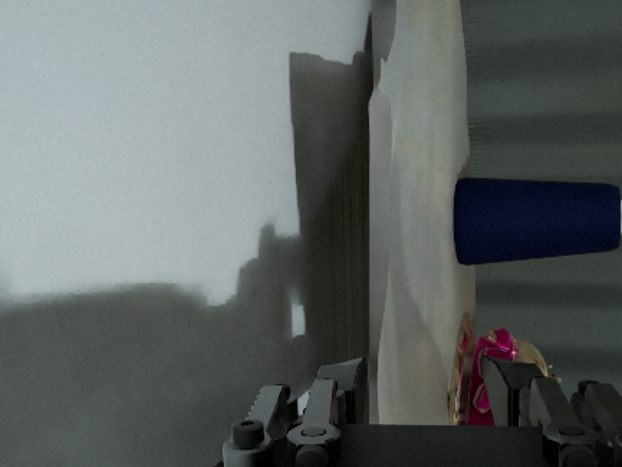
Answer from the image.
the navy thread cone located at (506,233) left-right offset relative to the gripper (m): right 0.057
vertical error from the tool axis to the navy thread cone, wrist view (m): up 0.036
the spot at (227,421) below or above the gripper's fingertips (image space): below
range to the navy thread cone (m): 0.404
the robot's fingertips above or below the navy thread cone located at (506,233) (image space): below
